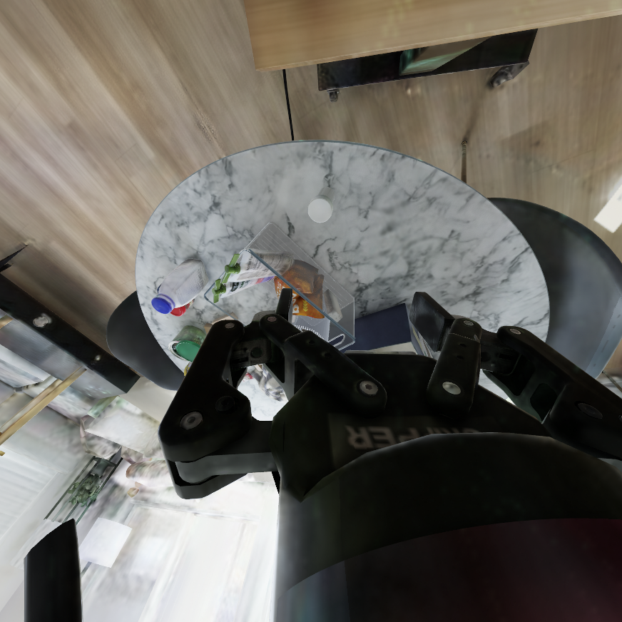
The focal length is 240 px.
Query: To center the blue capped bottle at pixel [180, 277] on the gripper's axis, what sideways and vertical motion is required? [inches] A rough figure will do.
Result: The sideways and vertical offset from the gripper's axis to the blue capped bottle at pixel [180, 277] is 11 in left and 4 in down.
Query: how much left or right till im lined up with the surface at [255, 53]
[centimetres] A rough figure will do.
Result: 10 cm left to line up with the surface at [255, 53].
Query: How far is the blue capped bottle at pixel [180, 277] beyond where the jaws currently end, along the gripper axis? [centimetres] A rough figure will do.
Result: I'd say 30 cm.
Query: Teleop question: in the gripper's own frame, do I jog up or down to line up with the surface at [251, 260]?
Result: For pointing at the surface at [251, 260], the required vertical shift in the gripper's frame is down.
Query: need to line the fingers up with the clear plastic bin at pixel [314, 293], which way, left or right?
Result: From what I can see, left.
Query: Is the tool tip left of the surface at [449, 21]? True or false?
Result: True.
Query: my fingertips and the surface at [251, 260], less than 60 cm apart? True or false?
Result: True.
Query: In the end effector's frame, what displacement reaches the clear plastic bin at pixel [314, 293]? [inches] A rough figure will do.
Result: The fingertips will meet the clear plastic bin at pixel [314, 293] after a gripper-frame move of 1 in left, 4 in down and 9 in forward.
